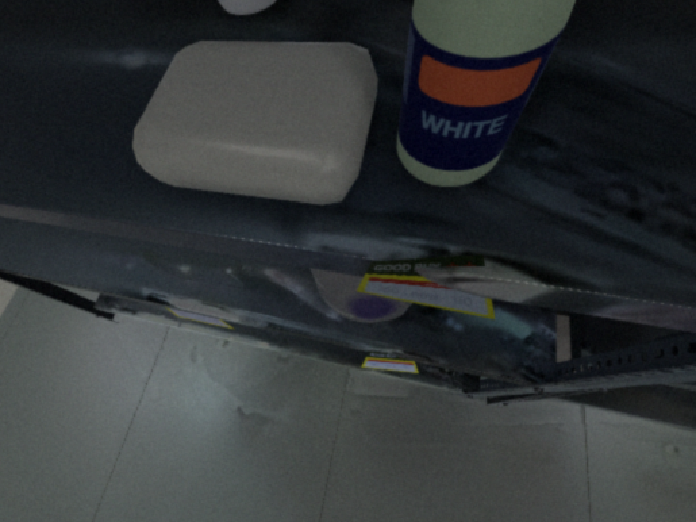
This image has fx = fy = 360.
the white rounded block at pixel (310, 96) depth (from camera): 21.9 cm.
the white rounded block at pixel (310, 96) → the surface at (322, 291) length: 37.5 cm.
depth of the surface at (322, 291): 56.2 cm.
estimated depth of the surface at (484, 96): 17.9 cm.
